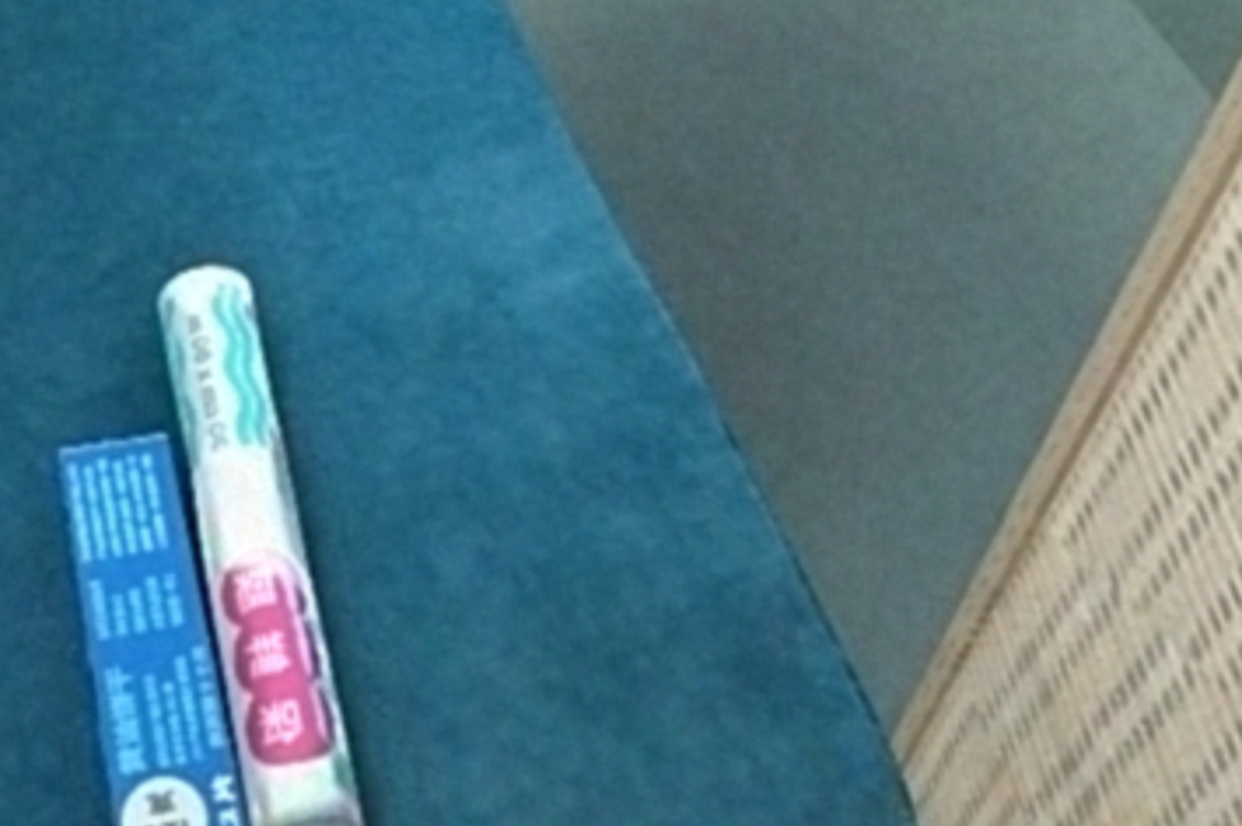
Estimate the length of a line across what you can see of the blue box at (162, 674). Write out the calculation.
True size: about 5.2 cm
Edge pixels: (91, 686), (213, 667)
Size in pixels = sqrt((213 - 91)^2 + (686 - 667)^2) = 123 px
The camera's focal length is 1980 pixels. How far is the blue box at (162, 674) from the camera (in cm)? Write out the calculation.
Distance from the camera = focal length * true size / size in pixels = 1980 * 5.2 / 123 = 83.7 cm
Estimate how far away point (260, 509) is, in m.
0.911
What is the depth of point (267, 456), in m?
0.935
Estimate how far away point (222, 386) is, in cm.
95.6
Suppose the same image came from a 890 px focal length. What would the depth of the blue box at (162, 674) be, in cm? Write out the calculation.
Distance from the camera = focal length * true size / size in pixels = 890 * 5.2 / 123 = 37.6 cm
